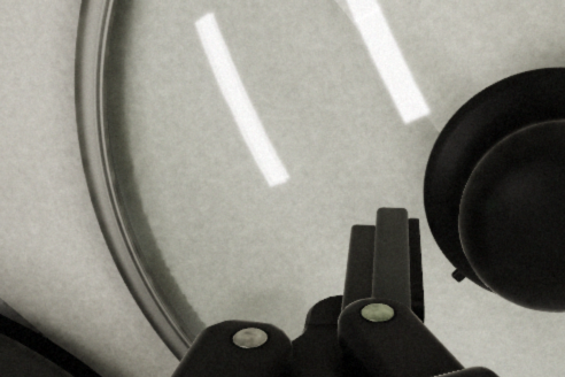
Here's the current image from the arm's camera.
(1) how far the surface at 43,25 from gripper fingers
Answer in meters. No need to be exact.
Solution: 0.15 meters.
(2) how far the surface at 68,367 from gripper fingers
Answer in meters. No need to be exact.
Solution: 0.17 meters.
(3) how far the surface at 70,178 from gripper fingers
Answer in meters. No need to be exact.
Solution: 0.14 meters.
